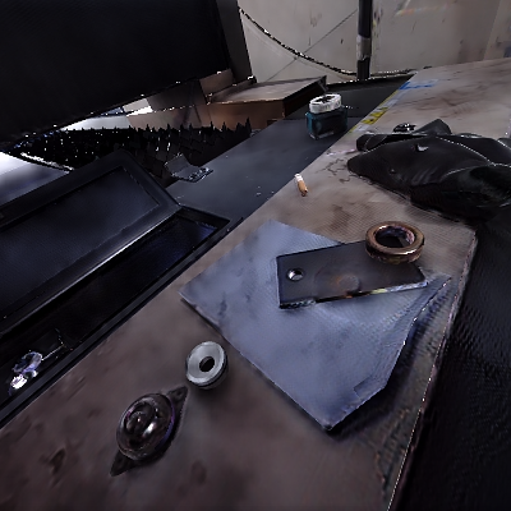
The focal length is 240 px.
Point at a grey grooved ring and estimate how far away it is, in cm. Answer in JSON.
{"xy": [216, 351], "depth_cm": 15.0}
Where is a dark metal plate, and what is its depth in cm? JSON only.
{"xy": [327, 270], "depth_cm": 18.6}
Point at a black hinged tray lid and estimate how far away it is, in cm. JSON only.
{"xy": [33, 229], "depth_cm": 31.4}
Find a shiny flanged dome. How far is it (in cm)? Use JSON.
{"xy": [137, 427], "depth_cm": 12.5}
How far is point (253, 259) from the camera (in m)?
0.221
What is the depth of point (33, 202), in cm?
31.7
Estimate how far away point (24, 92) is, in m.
0.498
